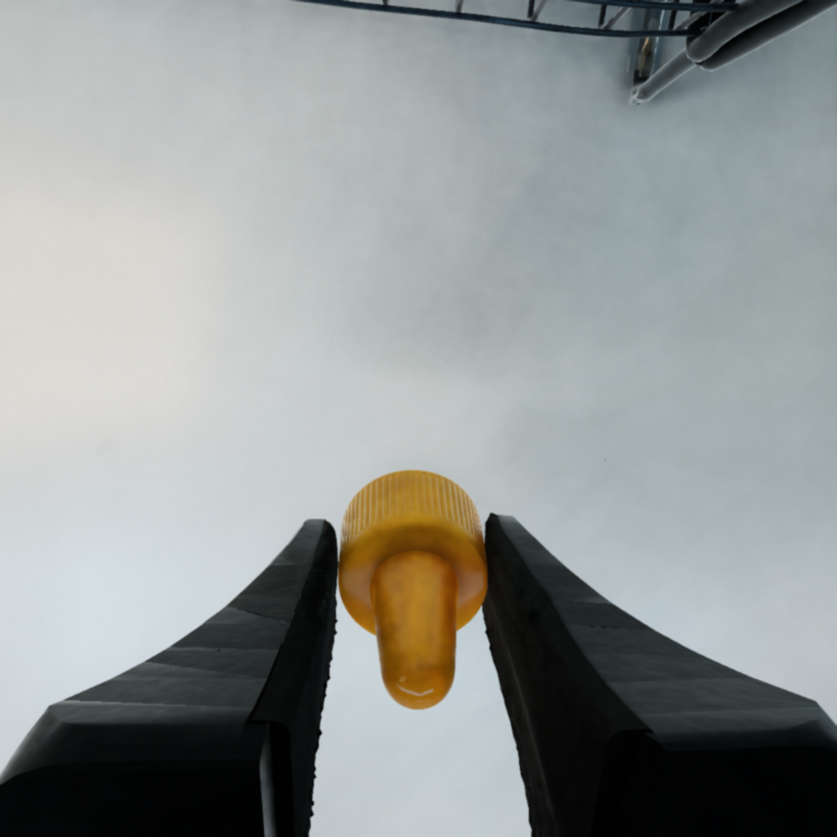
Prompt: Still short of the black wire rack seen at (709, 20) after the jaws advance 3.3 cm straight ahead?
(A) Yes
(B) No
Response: B

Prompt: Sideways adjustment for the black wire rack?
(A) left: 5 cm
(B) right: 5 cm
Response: B

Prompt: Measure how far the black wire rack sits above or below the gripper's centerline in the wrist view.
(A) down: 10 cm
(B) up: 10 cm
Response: B

